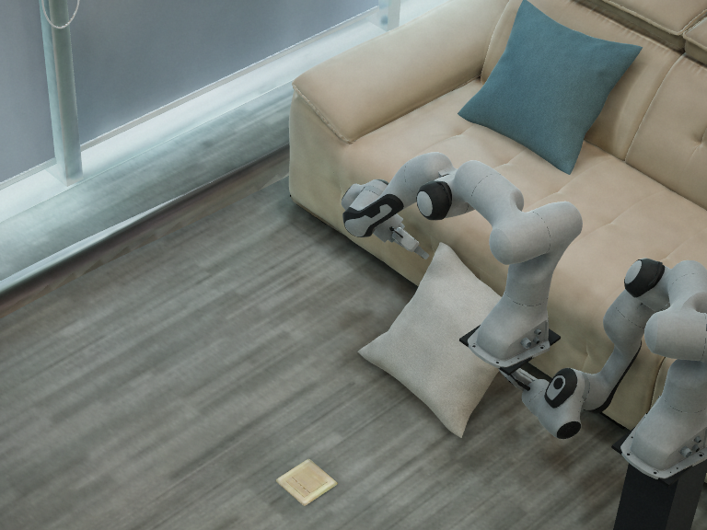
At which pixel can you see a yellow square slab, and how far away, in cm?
(281,482), 412.9 cm

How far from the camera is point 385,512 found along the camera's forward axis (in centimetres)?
406.8

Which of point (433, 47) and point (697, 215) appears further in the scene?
point (433, 47)

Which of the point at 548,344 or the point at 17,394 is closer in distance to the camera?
the point at 548,344

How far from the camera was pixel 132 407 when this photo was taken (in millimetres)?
4322

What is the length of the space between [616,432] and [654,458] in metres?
0.699

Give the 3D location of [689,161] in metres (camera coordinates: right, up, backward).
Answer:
(0.986, 0.304, -4.509)

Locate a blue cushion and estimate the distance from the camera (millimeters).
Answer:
(531,91), 4587 millimeters

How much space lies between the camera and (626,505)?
152.66 inches

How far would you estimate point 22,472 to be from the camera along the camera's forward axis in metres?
4.122

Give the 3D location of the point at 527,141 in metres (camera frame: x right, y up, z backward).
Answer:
(0.522, 0.372, -4.625)

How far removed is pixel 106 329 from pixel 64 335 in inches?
4.79

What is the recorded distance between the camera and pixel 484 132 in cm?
471.5

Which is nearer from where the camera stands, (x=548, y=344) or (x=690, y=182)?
(x=548, y=344)

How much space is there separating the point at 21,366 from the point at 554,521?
1.577 m

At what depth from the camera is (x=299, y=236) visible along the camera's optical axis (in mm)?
4928

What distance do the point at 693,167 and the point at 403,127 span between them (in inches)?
34.52

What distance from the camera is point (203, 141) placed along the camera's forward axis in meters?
5.296

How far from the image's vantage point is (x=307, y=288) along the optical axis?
473.7 centimetres
